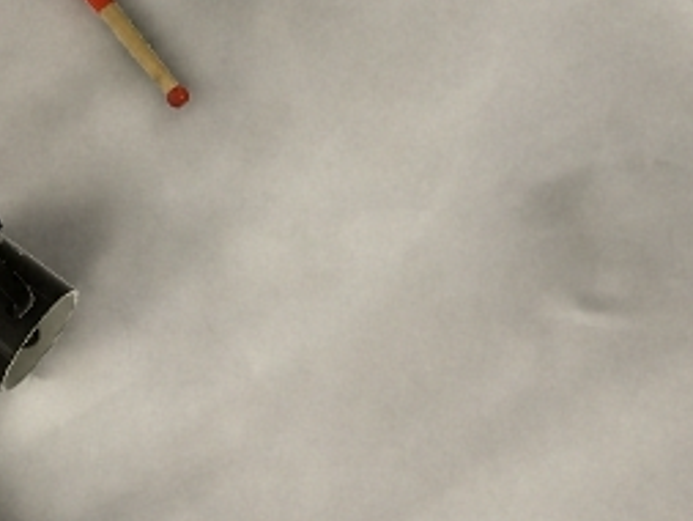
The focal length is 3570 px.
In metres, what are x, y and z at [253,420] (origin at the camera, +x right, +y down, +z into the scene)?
(-0.061, 0.106, 2.351)

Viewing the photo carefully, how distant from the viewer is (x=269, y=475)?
2340 millimetres

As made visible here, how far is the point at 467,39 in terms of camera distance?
2453 millimetres

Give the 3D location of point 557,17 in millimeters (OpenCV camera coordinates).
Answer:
(146, -168, 2464)

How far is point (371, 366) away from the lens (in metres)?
2.370

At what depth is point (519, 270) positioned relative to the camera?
7.877 feet

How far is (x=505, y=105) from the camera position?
2440 millimetres

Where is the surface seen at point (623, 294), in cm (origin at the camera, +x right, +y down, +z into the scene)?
(18.6, 2.3, 240.1)

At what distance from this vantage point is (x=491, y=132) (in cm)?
243.2

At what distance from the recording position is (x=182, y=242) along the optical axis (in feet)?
7.836

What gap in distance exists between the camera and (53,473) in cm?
232.9

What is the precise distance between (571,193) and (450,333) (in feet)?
0.432

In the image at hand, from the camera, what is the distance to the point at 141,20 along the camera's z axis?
2.439 m
